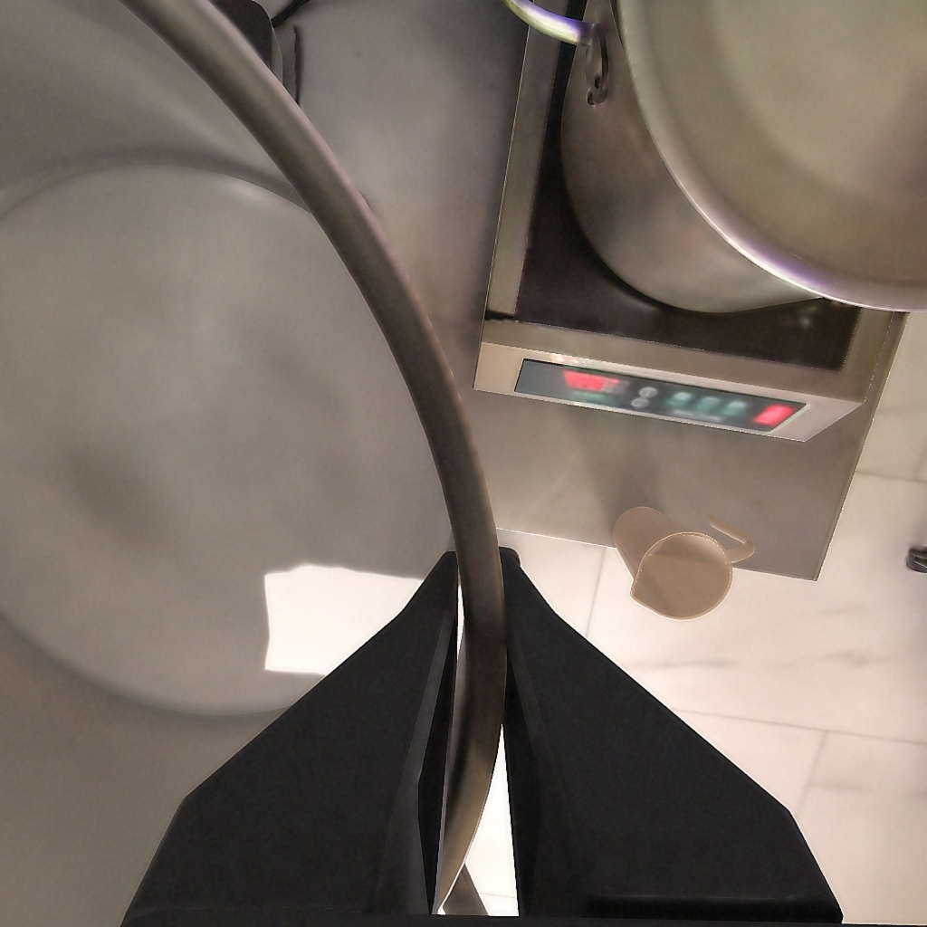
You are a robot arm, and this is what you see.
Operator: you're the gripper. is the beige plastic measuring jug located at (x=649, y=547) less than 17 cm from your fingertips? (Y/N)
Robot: N
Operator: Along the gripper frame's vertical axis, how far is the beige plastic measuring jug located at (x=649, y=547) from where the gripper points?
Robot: 21.3 cm down
